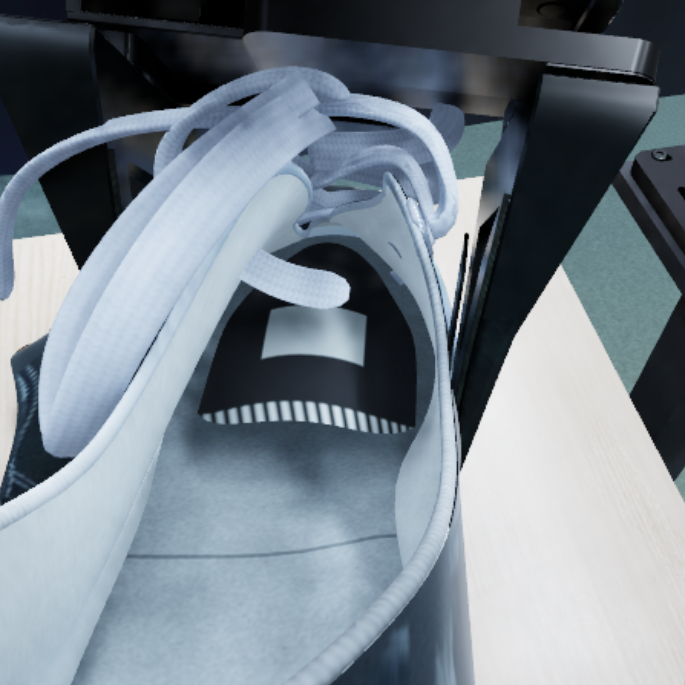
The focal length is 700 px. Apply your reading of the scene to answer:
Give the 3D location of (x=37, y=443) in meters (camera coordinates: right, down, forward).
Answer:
(-0.120, 0.042, 0.277)

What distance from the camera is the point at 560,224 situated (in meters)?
0.129

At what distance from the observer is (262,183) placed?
0.104 metres

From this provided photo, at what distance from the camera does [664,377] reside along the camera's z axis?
0.445 metres

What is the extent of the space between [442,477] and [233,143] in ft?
0.196

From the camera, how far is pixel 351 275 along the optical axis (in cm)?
16.6

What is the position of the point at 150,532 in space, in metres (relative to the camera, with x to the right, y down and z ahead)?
(-0.037, 0.037, 0.131)

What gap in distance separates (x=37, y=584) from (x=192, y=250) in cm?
4.6

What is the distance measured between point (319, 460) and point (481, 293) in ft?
0.169

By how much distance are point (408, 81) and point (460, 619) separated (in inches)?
4.29

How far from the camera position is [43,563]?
73mm

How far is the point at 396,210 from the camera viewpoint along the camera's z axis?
140 mm

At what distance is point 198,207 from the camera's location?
9.7 centimetres

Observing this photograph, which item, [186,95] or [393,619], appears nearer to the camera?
[393,619]

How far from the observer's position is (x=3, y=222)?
0.463 ft

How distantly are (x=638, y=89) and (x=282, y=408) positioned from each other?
8.1cm

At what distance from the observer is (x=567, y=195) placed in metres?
0.127

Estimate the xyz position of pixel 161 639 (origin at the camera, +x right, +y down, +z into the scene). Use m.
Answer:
(-0.029, 0.049, 0.108)
